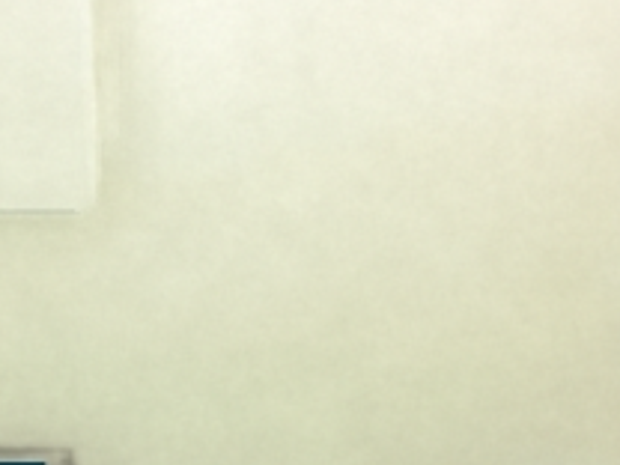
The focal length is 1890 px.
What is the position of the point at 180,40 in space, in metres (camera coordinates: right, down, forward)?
(-0.010, -0.015, 0.144)

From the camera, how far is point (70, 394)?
0.171 meters

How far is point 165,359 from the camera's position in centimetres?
16.8

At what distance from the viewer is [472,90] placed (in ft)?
0.490

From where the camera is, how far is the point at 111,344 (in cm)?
16.7

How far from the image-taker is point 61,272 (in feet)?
0.526

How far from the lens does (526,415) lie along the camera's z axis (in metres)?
0.176

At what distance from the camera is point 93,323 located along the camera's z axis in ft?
0.541

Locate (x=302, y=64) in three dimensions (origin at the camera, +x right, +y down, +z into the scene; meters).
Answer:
(-0.001, -0.013, 0.147)

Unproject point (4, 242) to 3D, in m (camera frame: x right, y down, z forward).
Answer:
(-0.026, 0.001, 0.158)

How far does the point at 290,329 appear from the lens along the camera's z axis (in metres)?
0.167

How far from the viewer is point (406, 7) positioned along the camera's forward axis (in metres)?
0.144
